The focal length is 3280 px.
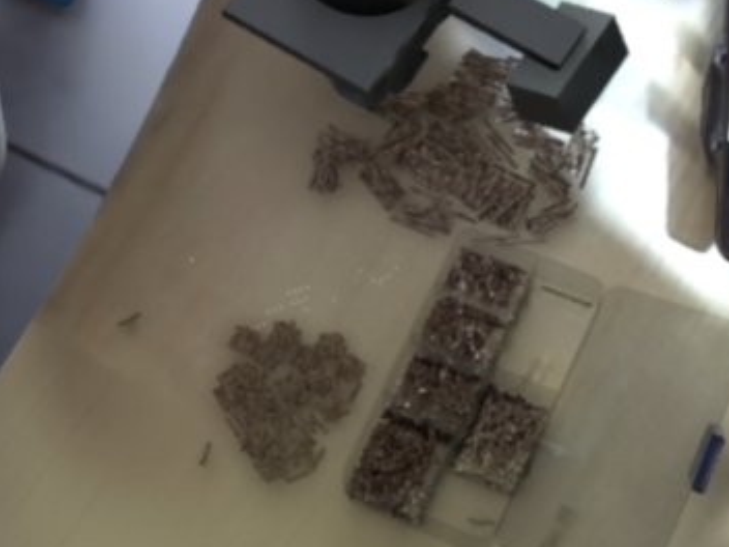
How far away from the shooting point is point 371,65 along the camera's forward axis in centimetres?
122.5

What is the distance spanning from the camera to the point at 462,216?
132.0cm

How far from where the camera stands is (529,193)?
4.341ft

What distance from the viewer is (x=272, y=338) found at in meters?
1.294

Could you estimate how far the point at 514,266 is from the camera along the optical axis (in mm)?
1302

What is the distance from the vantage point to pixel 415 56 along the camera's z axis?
1.258m

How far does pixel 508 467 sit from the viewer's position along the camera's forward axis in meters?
1.267

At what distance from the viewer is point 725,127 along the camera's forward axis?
131.5 cm
